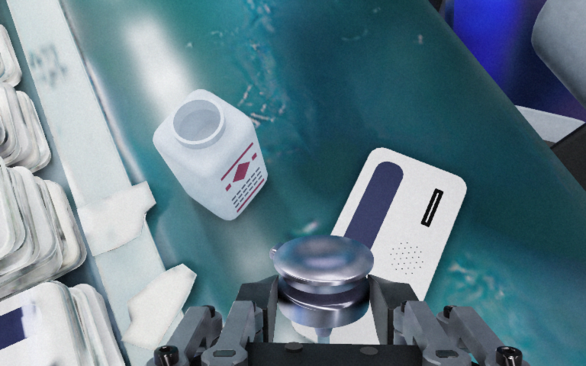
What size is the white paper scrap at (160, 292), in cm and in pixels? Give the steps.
True span ≈ 6.5 cm
Edge pixels: (129, 343), (179, 264)
Apparent span = √((179 - 129)² + (343 - 264)²) = 93 px
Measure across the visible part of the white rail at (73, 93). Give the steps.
True span ≈ 4.6 cm
Edge pixels: (42, 104), (92, 87)
Apparent span = √((92 - 42)² + (104 - 87)²) = 53 px
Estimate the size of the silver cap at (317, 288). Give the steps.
True span ≈ 4.0 cm
Edge pixels: (277, 296), (368, 280)
Apparent span = √((368 - 277)² + (296 - 280)²) = 92 px
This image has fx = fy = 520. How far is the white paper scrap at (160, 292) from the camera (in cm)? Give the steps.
Distance from the camera = focal length · true span / apparent span = 520 · 6.5 / 93 = 36.3 cm
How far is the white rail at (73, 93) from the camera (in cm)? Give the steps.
Distance from the camera = focal length · true span / apparent span = 520 · 4.6 / 53 = 45.1 cm
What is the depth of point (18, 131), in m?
0.420
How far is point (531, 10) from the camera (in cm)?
140.5
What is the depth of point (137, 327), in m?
0.370
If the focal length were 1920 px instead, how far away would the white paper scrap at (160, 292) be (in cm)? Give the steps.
Distance from the camera = focal length · true span / apparent span = 1920 · 6.5 / 93 = 134.2 cm
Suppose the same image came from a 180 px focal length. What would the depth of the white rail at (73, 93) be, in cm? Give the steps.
Distance from the camera = focal length · true span / apparent span = 180 · 4.6 / 53 = 15.6 cm
